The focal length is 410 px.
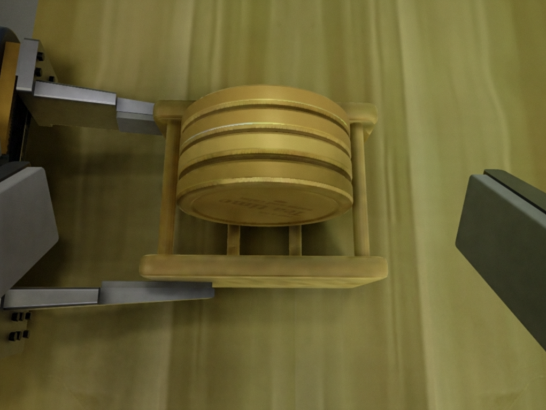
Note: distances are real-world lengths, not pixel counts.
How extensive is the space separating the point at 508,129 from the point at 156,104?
0.21 metres

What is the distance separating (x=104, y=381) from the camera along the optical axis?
0.716 ft

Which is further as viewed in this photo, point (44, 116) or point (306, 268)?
point (44, 116)

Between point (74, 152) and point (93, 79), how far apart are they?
5.0 cm

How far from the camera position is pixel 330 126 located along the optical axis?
0.523 ft

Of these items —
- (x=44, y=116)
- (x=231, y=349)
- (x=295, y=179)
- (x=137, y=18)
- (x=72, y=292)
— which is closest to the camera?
(x=295, y=179)

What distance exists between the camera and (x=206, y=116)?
0.16 meters

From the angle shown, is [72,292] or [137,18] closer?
[72,292]

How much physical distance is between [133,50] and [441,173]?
8.30 inches

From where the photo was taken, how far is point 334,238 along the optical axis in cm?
24.0

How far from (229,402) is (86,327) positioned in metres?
0.09

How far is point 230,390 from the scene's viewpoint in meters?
0.22

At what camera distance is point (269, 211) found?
0.18 m

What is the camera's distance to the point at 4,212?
0.239 feet

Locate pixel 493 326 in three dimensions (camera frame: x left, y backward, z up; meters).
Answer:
(-0.123, -0.229, -0.068)

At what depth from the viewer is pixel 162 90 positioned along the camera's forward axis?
0.26m

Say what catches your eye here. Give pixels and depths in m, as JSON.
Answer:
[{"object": "light wooden coaster holder", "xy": [169, 119], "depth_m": 0.181}]

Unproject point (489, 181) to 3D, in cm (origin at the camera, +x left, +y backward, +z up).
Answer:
(-4.3, -8.2, 0.5)
